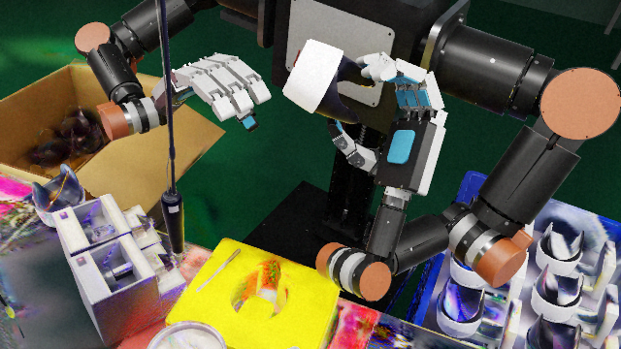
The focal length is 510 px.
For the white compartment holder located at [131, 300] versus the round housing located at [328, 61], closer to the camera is the round housing.
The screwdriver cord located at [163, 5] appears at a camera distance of 24 inches.
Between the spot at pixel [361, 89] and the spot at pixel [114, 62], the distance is 21 inches.
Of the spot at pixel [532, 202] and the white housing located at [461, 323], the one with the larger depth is the white housing located at [461, 323].
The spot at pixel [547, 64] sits 35 inches from the camera.
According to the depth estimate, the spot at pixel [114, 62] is 44 inches from the camera.
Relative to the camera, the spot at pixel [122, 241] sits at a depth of 39 inches.
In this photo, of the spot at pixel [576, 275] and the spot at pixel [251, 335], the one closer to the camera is the spot at pixel [251, 335].
